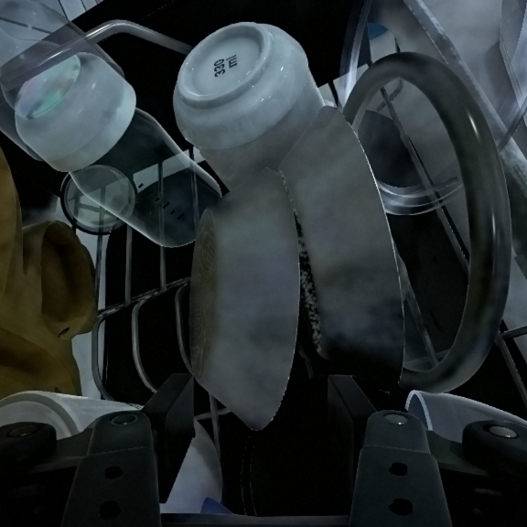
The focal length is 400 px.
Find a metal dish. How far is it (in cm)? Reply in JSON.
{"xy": [367, 287], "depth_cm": 13.4}
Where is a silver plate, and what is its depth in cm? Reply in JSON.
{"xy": [245, 271], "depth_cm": 15.9}
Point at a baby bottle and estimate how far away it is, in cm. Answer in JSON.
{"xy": [154, 196], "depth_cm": 23.7}
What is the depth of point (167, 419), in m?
0.097
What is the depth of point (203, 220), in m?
0.210
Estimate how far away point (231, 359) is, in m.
0.163
